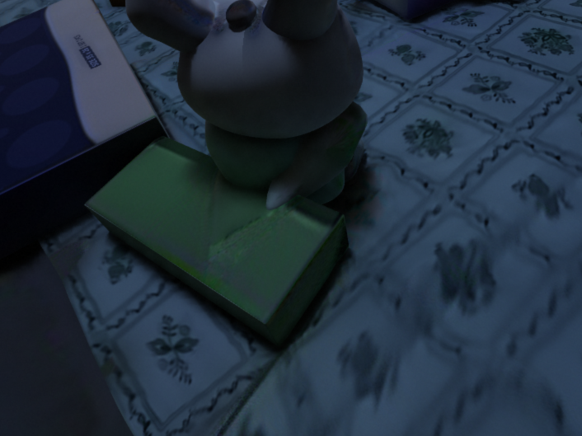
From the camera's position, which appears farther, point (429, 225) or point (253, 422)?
point (429, 225)

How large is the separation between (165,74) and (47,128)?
17.4 centimetres

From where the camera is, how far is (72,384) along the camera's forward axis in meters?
0.293

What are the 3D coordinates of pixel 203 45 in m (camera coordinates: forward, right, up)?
(0.243, -0.052, 0.102)

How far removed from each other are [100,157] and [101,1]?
477mm

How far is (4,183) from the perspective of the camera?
33.7 cm

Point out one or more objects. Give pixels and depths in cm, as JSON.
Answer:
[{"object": "white plush rabbit", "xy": [305, 117], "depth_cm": 25.7}, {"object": "small green carton", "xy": [269, 288], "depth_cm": 25.2}]

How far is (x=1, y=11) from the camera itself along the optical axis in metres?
0.712

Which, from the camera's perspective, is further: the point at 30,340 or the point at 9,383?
the point at 30,340

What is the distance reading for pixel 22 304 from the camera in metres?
0.350

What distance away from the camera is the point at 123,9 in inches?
25.44

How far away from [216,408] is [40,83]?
1.240 feet

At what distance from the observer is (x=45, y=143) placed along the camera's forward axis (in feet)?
1.179

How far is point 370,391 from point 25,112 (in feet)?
1.304

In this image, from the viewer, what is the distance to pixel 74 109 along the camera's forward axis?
0.384 meters

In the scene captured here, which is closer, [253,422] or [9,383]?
[253,422]

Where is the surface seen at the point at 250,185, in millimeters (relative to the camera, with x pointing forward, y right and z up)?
(301, -30, 24)

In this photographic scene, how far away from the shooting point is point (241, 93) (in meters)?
0.243
